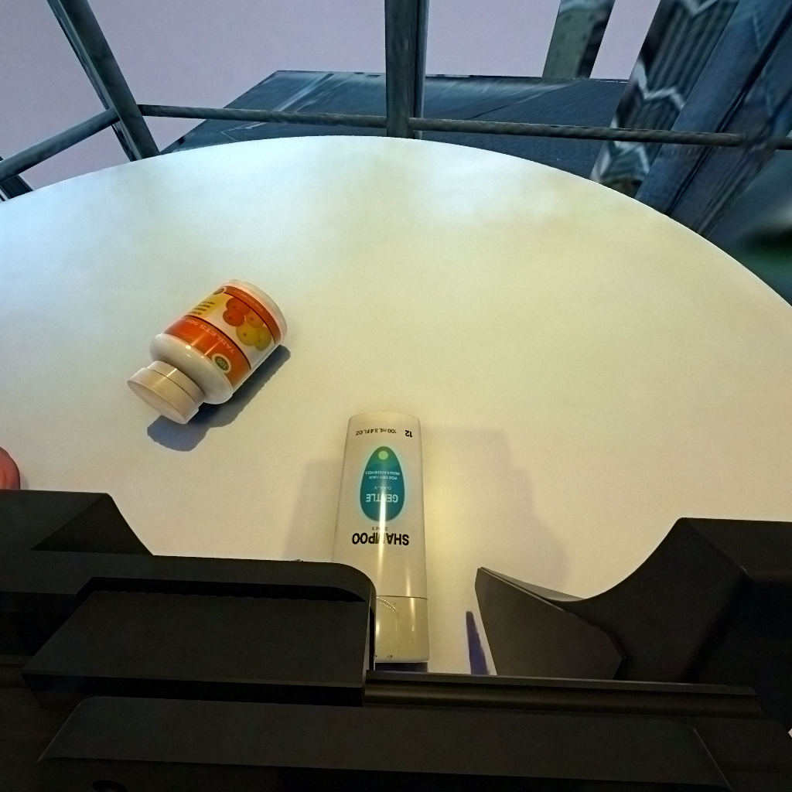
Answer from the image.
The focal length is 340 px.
What does the arm have to do, in the gripper's frame, to bring its fingertips to the white shampoo bottle at pixel (374,535) (cm)? Use signs: + is right and down and forward. [-0.8, -0.5, +1.6]
What does the arm have to do, in the gripper's frame, to bring its fingertips to the spot at (411,254) (cm)? Use signs: + is right and down and forward. [+1.4, -12.6, +28.2]
What does the arm have to do, in the gripper's frame, to bring its fingertips to the spot at (147,264) (cm)? Count right and down and forward as positive. [-25.6, -11.7, +26.3]
The spot at (534,551) within 3.5 centimeters of the fingers' ends? Write 1 for yes and 0 for no. 0
